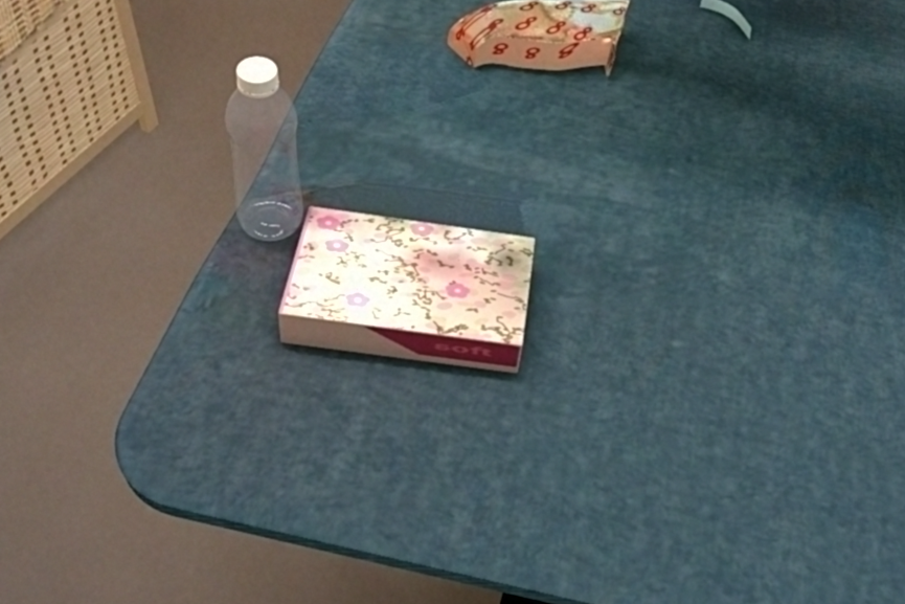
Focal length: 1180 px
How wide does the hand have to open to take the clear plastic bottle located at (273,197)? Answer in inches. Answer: 2.0 inches
